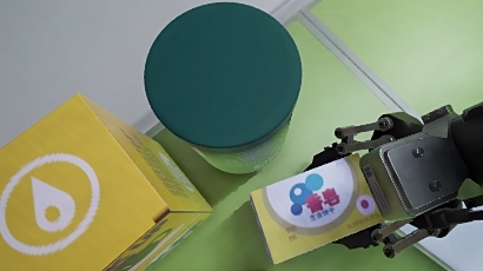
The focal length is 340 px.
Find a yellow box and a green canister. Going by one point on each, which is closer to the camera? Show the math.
Yellow box: pixel (106, 202), depth ≈ 18.9 cm
Green canister: pixel (253, 68), depth ≈ 22.2 cm
Depths: 18.9 < 22.2
Answer: yellow box
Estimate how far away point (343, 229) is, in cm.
26.6
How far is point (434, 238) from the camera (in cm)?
31.0
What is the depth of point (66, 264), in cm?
18.0
